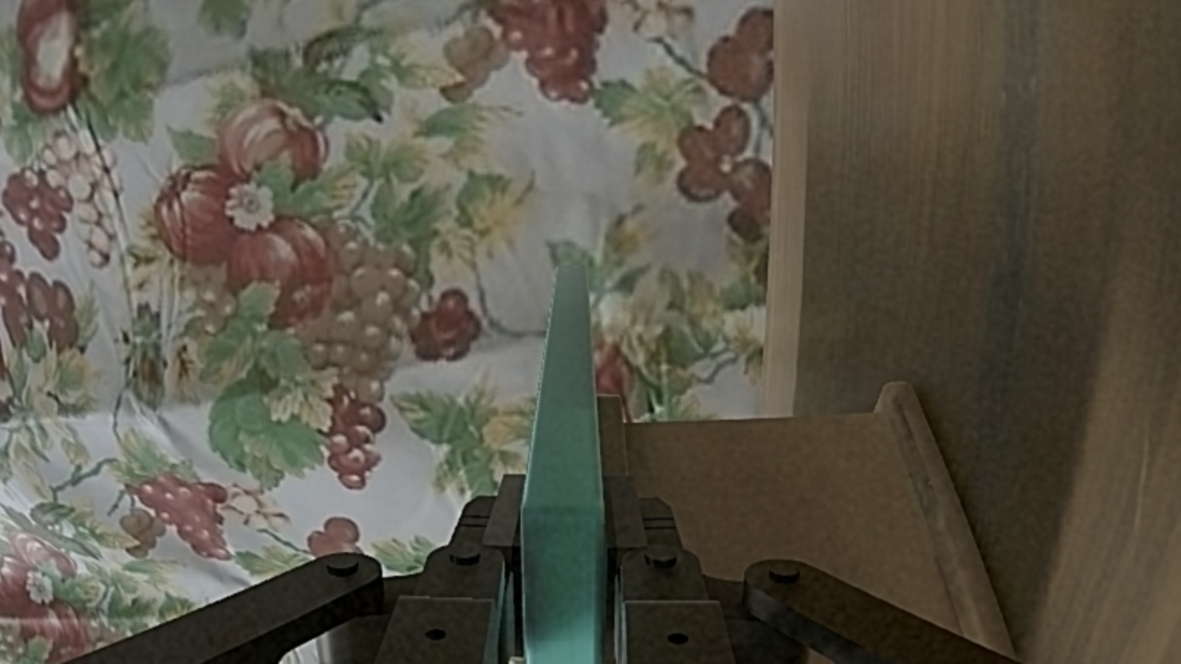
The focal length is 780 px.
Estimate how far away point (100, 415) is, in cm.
45.8
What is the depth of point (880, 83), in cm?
27.5
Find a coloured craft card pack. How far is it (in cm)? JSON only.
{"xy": [561, 616], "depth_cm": 12.2}
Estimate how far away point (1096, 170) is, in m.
0.150
